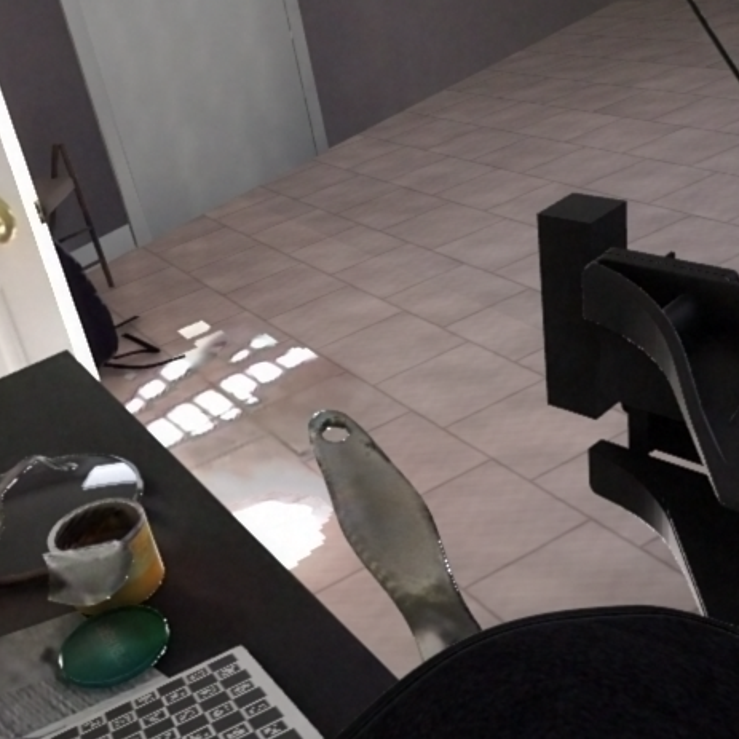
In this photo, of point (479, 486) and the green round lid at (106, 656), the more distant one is point (479, 486).
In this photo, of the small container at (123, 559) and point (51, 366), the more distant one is point (51, 366).
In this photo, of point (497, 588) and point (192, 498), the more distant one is point (497, 588).
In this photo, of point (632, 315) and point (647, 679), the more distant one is point (632, 315).
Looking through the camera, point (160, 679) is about 76.2 centimeters away.
